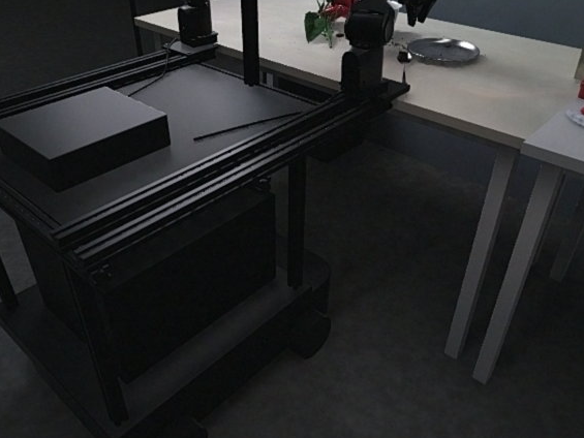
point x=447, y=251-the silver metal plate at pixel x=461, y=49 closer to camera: the silver metal plate at pixel x=461, y=49
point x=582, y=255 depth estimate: 1.99 metres
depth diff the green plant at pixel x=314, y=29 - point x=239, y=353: 0.33 metres
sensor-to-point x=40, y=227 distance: 0.88 metres
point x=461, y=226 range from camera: 2.13 metres
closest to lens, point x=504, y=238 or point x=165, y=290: point x=165, y=290
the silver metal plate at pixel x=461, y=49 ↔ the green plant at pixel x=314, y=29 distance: 0.44 metres
